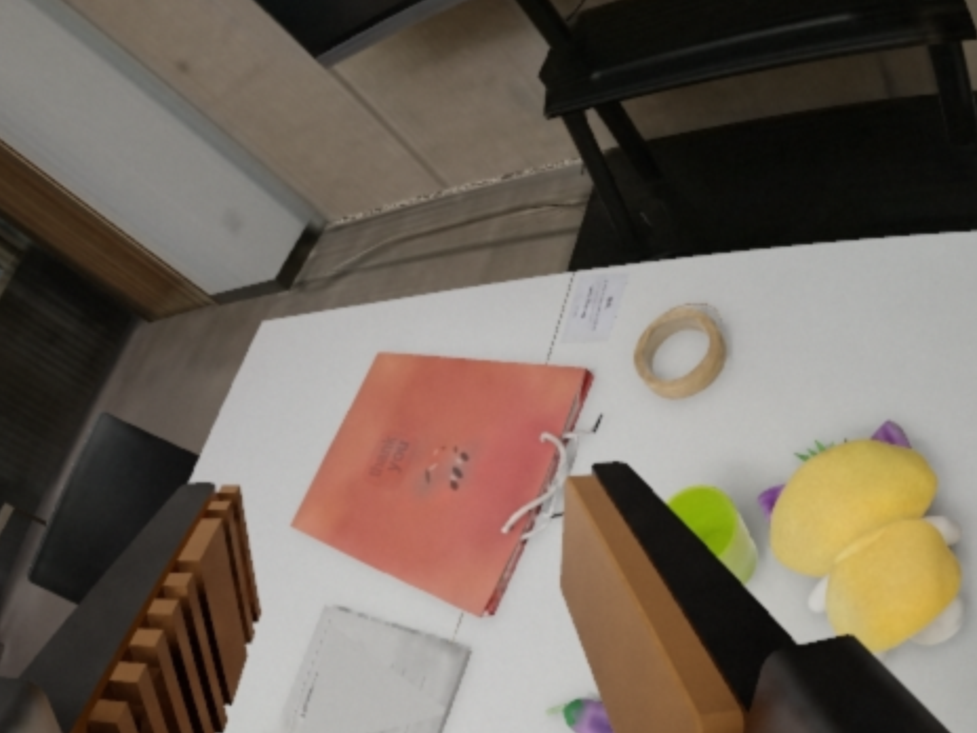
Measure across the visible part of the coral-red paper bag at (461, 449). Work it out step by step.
True span ≈ 29.7 cm
Edge pixels: (397, 578), (505, 362)
Span in the image = sqrt((505 - 397)^2 + (578 - 362)^2) = 241 px
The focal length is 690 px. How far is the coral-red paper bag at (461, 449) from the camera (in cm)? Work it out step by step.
Distance = focal length * true span / span in the image = 690 * 29.7 / 241 = 85.0 cm
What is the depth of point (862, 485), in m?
0.443
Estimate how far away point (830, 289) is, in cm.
60.6
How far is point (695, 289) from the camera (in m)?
0.727
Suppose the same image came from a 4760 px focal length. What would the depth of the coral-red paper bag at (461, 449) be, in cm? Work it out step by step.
Distance = focal length * true span / span in the image = 4760 * 29.7 / 241 = 586.6 cm
